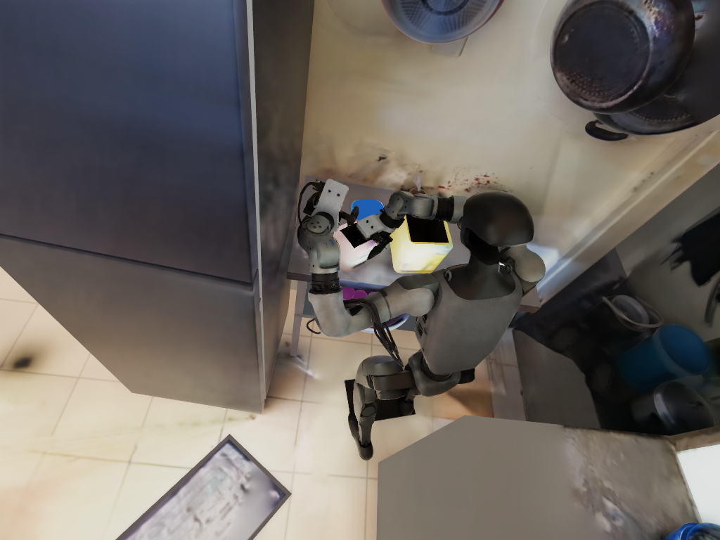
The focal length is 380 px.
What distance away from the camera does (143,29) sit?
14.15 inches

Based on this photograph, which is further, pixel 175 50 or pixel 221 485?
pixel 221 485

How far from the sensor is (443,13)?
2.409 feet

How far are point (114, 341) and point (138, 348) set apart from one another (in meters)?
0.063

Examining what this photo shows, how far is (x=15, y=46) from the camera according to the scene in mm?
388

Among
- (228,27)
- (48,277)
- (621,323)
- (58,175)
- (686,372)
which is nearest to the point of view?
(228,27)

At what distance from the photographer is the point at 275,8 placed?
487 millimetres

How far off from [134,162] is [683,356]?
233.0 centimetres

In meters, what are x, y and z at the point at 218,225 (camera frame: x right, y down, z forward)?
(-0.219, -0.069, 0.588)

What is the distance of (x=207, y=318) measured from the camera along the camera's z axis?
0.866 meters

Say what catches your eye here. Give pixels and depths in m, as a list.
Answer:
- blue plastic container (669,352): 1.831 m

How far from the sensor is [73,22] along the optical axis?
0.361 metres

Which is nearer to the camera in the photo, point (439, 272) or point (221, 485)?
point (439, 272)

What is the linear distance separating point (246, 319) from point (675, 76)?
3.191ft

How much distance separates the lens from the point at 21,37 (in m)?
0.379

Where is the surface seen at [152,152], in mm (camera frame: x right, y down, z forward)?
(-263, -149, 483)

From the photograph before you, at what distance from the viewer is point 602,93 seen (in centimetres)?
79.3

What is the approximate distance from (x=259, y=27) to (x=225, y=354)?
83.1 cm
